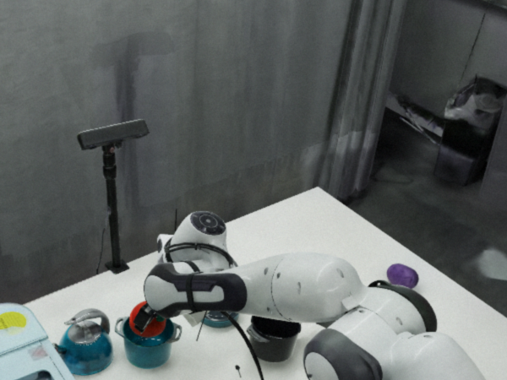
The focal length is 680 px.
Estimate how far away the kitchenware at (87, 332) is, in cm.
144.0
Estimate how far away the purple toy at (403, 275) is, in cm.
177.2
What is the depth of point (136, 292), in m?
1.718
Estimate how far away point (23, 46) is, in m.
1.776
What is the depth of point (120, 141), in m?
1.553
